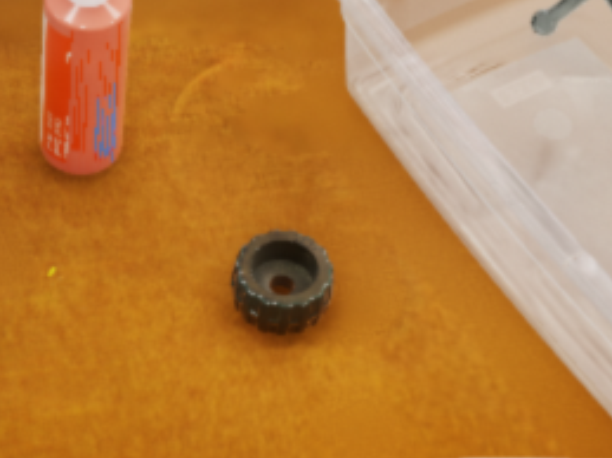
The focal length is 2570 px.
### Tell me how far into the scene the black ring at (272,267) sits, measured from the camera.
Roughly 1.54 meters from the viewpoint.

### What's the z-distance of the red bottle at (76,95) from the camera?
1.52 meters.

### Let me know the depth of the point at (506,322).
It's about 1.55 meters away.

